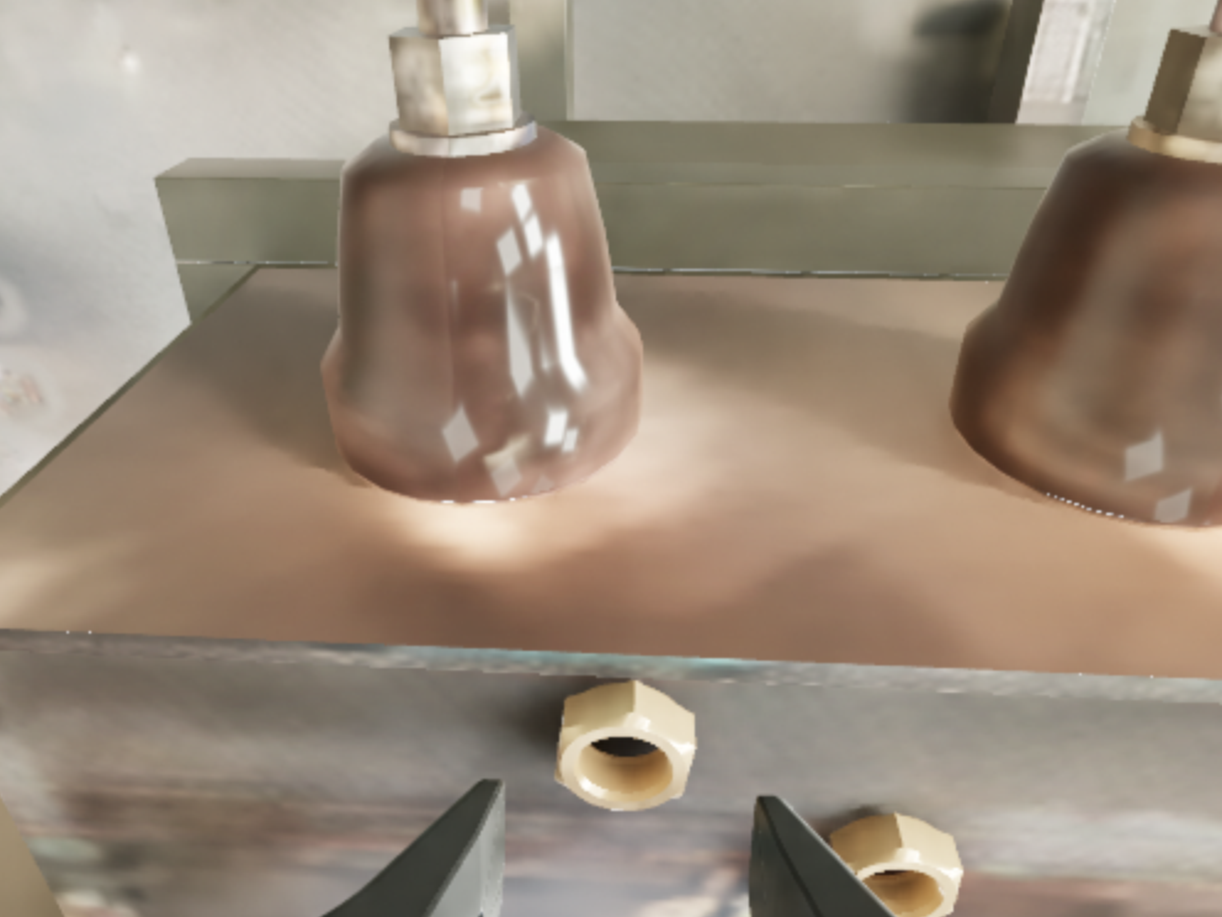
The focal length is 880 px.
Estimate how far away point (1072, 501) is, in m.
0.133
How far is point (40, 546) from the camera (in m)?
0.128
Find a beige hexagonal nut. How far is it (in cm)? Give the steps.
Location: (622, 708)
Edge pixels: (559, 736), (691, 755)
Apparent size = √((691 - 559)² + (755 - 736)²) = 133 px
Real size ≈ 1.6 cm
Depth = focal length · real size / apparent size = 880 · 1.6 / 133 = 10.6 cm
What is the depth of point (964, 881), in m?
0.131
